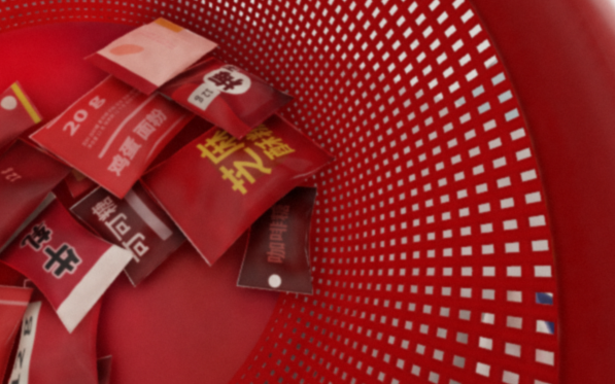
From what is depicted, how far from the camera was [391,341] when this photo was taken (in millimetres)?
177

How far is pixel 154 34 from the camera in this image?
0.157 meters

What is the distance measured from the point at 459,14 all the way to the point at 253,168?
0.305ft

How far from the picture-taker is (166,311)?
14.2 cm

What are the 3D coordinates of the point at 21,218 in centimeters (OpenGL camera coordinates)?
(-12.7, -1.2, -12.2)

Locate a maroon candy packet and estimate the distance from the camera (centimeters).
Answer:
[15, 171], 12.7 centimeters

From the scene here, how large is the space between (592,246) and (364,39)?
0.101 meters

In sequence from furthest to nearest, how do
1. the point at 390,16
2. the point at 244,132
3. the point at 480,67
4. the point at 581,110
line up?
the point at 244,132, the point at 390,16, the point at 480,67, the point at 581,110

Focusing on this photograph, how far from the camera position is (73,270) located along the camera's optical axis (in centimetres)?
12.1

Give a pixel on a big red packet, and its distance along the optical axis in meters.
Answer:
(209, 184), 0.142 meters

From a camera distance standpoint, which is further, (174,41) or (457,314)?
(174,41)

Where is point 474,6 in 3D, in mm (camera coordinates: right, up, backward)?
(47, 55, -101)

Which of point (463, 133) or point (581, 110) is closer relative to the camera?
point (581, 110)

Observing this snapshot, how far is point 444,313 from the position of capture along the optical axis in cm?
19.0

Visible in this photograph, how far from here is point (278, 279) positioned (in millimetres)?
152

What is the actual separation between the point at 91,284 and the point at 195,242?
0.150 ft

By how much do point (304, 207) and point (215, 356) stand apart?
0.078 m

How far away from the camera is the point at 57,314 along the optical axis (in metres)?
0.120

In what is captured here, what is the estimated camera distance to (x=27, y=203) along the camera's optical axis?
12.3 cm
